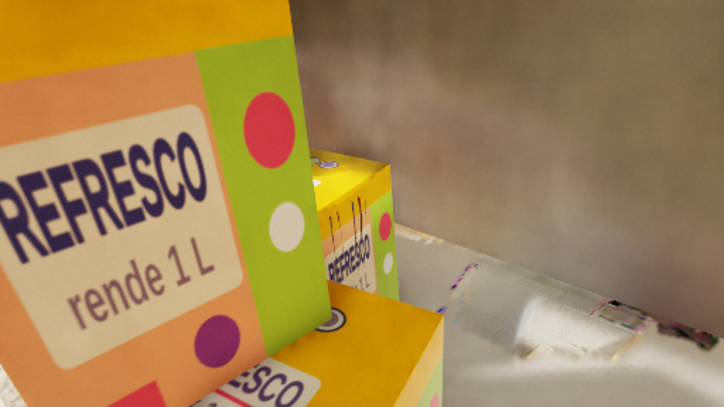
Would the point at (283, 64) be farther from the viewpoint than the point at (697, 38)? No
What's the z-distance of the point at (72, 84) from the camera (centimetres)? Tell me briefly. 8.4cm.
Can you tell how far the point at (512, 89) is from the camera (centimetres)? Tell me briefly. Roughly 30.9cm.
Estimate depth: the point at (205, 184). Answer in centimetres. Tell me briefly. Close to 10.8cm.
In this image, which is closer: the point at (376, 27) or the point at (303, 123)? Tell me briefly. The closer one is the point at (303, 123).
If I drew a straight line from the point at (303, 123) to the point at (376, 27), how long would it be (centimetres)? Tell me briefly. Looks like 27.9cm.
